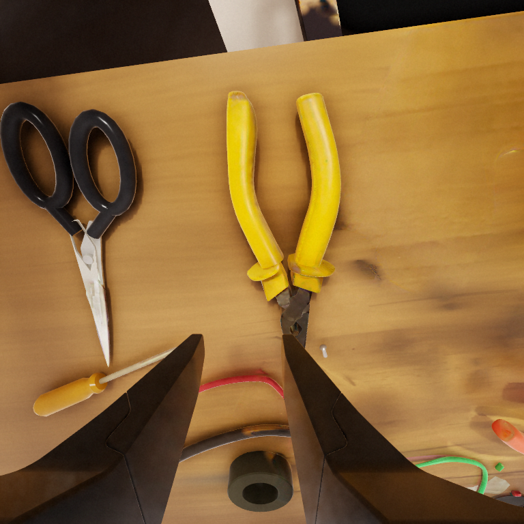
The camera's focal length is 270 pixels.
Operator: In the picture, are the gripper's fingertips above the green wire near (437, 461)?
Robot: Yes.
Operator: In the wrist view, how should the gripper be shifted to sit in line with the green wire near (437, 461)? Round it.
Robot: Right by 16cm, down by 19cm.
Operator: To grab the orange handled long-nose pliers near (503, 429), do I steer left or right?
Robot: Right.
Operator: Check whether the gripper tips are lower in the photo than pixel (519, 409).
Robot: No.
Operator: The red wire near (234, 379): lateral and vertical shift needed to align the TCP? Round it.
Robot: Left by 1cm, down by 9cm.
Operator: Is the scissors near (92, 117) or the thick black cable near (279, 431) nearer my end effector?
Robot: The scissors.
